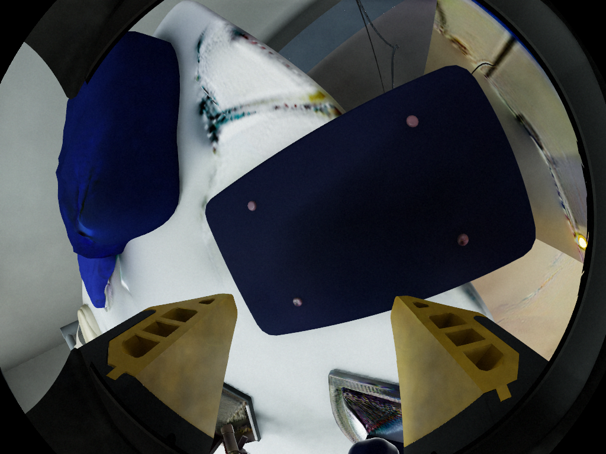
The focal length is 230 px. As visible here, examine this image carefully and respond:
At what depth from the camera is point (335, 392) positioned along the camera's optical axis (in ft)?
0.514

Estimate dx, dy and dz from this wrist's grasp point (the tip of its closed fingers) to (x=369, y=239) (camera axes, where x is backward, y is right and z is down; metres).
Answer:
(-0.031, 0.033, -0.027)

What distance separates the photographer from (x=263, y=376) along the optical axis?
0.195 m

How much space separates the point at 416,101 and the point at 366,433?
238 millimetres

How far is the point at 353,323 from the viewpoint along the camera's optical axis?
0.147 m

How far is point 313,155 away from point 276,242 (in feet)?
0.198

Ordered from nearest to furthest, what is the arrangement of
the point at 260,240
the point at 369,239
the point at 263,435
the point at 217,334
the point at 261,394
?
the point at 217,334
the point at 369,239
the point at 260,240
the point at 261,394
the point at 263,435

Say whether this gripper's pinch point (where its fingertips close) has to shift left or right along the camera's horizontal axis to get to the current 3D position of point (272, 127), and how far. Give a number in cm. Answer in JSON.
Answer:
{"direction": "left", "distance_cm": 2.4}

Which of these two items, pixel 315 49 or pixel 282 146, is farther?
pixel 315 49

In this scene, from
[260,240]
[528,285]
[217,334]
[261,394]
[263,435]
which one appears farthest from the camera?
[528,285]

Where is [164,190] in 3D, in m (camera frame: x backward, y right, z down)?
(-0.170, -0.117, -0.031)

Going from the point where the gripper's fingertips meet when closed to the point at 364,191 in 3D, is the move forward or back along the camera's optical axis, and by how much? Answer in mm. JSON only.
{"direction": "forward", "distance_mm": 27}

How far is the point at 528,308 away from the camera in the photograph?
610 mm

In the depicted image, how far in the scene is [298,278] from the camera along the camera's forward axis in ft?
0.484

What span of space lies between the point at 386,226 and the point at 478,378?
0.094 meters

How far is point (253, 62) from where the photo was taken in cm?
13.4

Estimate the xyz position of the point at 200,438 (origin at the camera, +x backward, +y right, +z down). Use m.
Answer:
(-0.052, -0.037, 0.077)

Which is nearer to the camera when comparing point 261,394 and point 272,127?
point 272,127

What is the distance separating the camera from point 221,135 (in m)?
0.159

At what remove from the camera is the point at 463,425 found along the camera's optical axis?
29 mm

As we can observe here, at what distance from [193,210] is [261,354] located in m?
0.144

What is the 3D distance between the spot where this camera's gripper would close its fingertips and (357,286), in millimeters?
48

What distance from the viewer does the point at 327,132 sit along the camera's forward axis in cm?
12.3

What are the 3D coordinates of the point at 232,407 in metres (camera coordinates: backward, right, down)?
(-0.202, -0.081, 0.208)

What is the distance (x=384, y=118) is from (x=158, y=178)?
172 mm

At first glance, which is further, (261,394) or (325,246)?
(261,394)

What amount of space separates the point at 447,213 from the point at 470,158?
33 mm
